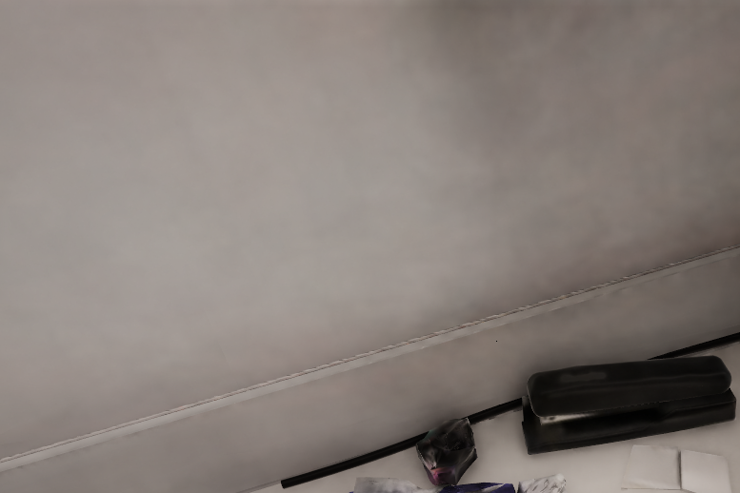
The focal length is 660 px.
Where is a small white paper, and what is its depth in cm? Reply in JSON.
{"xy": [649, 460], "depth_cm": 50.7}
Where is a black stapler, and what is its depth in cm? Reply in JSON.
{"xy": [594, 390], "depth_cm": 51.0}
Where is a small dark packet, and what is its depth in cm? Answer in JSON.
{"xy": [442, 447], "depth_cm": 51.2}
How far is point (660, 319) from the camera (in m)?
0.56
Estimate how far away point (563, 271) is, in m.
0.53
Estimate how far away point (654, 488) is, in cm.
48.5
